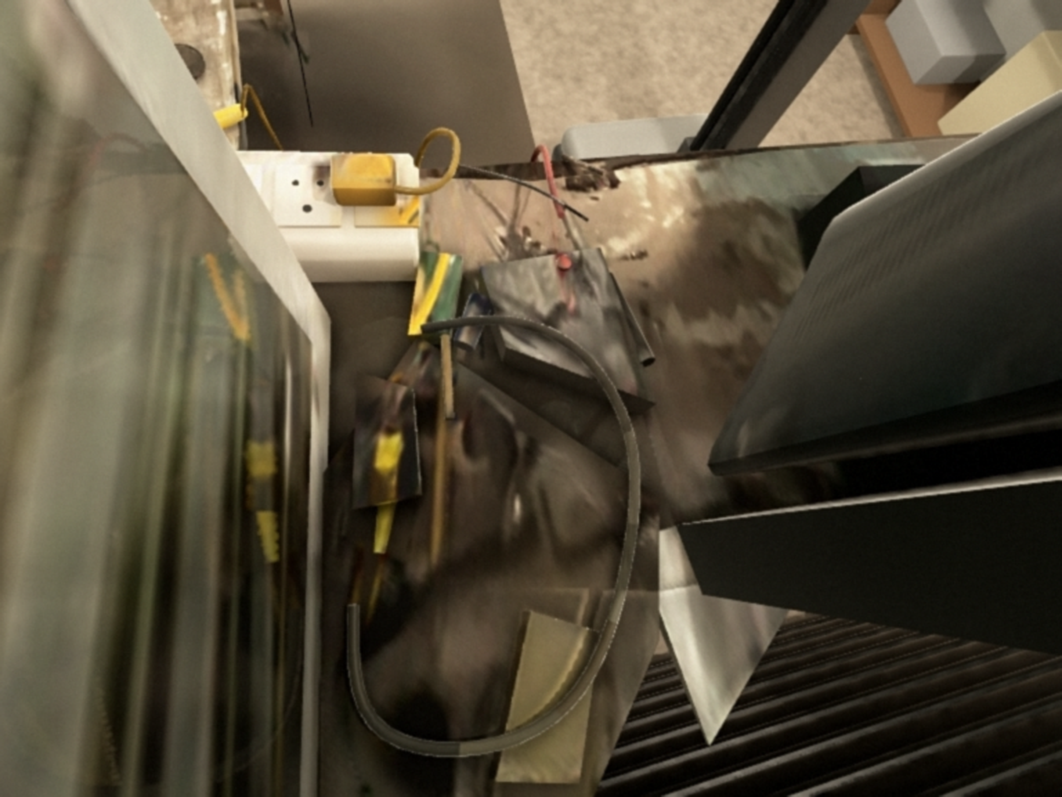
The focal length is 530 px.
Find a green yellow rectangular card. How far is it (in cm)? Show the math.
Location: (441, 284)
Opposite edges: (413, 297), (457, 303)
Apparent size = √((457 − 413)² + (303 − 297)²) = 44 px
Physical size ≈ 3.1 cm
Depth = focal length × physical size ÷ apparent size = 530 × 3.1 ÷ 44 = 37.3 cm
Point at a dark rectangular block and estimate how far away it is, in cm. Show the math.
Location: (389, 449)
Opposite edges: (386, 503), (390, 382)
Apparent size = √((390 − 386)² + (503 − 382)²) = 121 px
Physical size ≈ 8.1 cm
Depth = focal length × physical size ÷ apparent size = 530 × 8.1 ÷ 121 = 35.5 cm
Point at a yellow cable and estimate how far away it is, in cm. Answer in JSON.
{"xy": [443, 183], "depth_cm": 37.3}
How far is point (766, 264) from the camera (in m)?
0.449
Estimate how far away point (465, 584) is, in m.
0.334
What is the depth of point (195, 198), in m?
0.176
